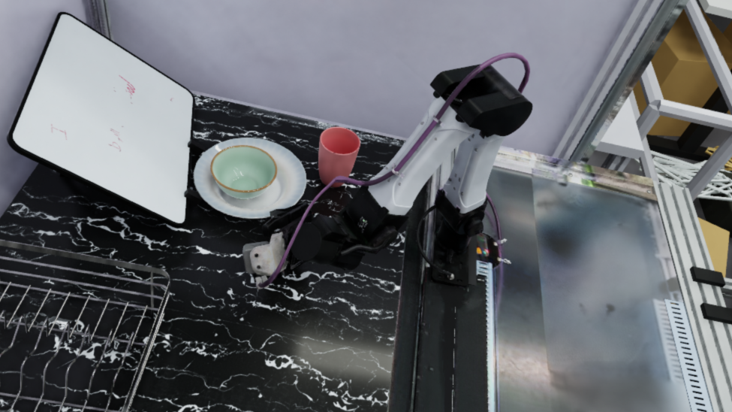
Given the spot at (423, 146) and the pink cup at (338, 162), the farther one from the lens is the pink cup at (338, 162).
The silver wire dish rack at (133, 391) has a depth from the camera of 81.3 centimetres.
In this photo, of the spot at (91, 0) and the whiteboard at (112, 122), the more distant one is the spot at (91, 0).
Measured point to point, the silver wire dish rack at (133, 391) and the green bowl at (239, 168) are 49.8 centimetres apart.
Looking through the camera, the spot at (257, 203) is about 117.0 centimetres away.
In terms of distance to the camera, between the spot at (248, 251) and the green bowl at (239, 168) the larger belongs to the green bowl at (239, 168).
The distance from the camera to the spot at (251, 30) is 129.4 centimetres.
